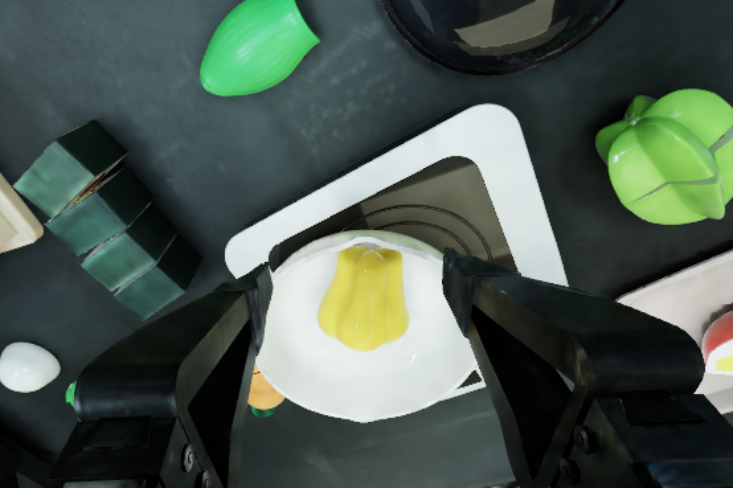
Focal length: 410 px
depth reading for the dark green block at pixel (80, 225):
0.205 m
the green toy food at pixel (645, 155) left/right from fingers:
right 0.127 m
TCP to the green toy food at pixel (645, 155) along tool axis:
0.051 m
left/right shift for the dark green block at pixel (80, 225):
left 0.132 m
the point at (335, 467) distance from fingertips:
0.296 m
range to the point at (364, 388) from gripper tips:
0.121 m
